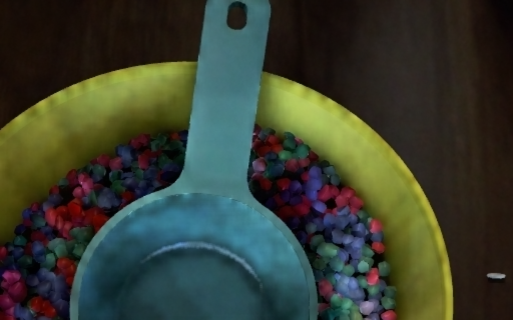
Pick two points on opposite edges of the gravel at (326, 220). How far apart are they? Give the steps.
Real size ≈ 2.9 cm
Opposite edges: (294, 180), (346, 245)
Size in pixels = √((346 - 294)² + (245 - 180)²) = 83 px
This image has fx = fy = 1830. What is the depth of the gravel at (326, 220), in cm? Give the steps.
Distance from the camera = focal length × real size / size in pixels = 1830 × 2.9 / 83 = 63.9 cm
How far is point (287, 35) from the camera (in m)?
0.72
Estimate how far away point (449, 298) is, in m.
0.59
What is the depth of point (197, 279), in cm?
63.9
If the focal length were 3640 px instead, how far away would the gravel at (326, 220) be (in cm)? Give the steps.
Distance from the camera = focal length × real size / size in pixels = 3640 × 2.9 / 83 = 127.2 cm
